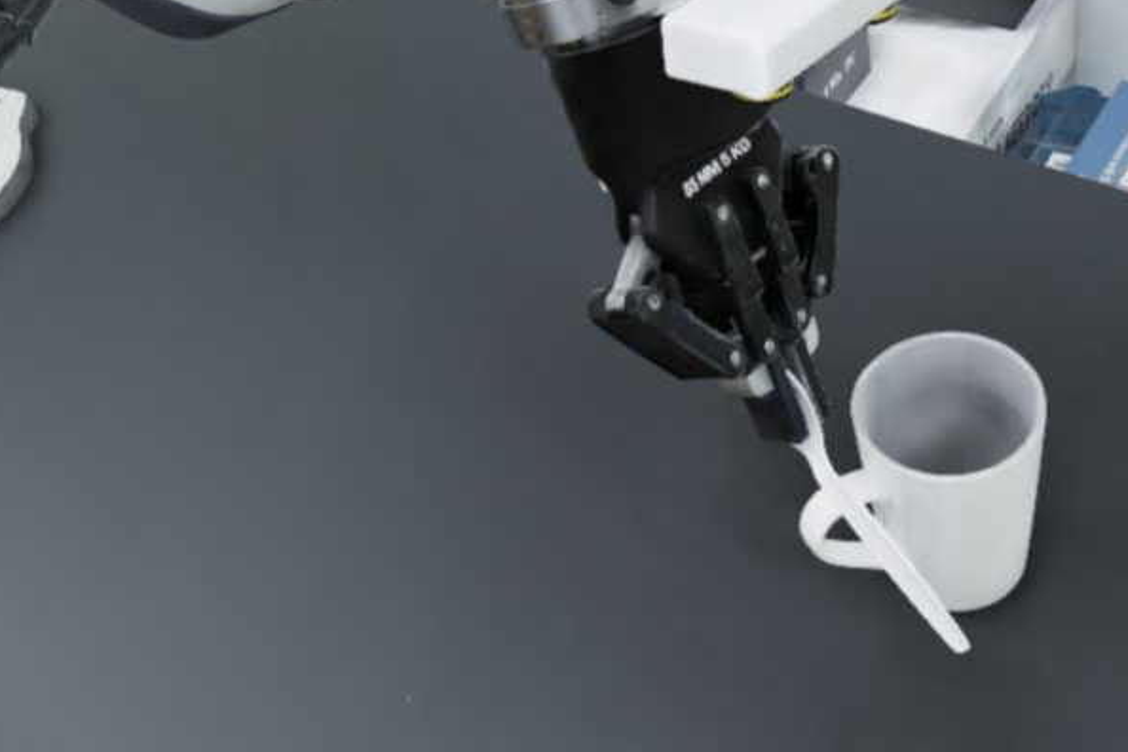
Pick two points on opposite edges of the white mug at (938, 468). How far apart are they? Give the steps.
Real size ≈ 8.0 cm
Edges: (860, 457), (1036, 482)
Size in pixels = √((1036 - 860)² + (482 - 457)²) = 178 px
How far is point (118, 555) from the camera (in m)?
0.960
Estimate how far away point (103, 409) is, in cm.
104.0
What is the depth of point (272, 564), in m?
0.930
